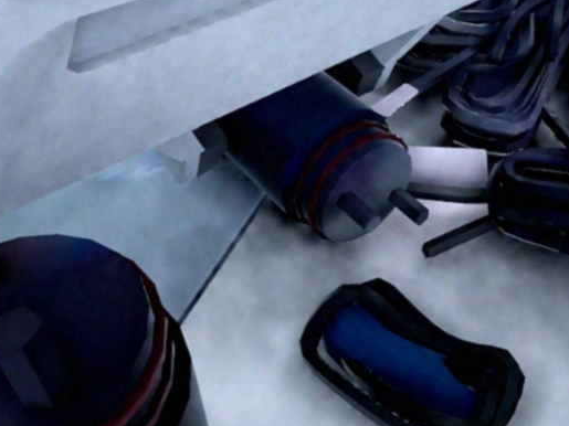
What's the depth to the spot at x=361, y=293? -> ~179 mm
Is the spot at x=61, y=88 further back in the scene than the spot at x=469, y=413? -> no
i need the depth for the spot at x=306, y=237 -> ~220 mm
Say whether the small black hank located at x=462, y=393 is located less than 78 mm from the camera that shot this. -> no
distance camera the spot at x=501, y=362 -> ~159 mm
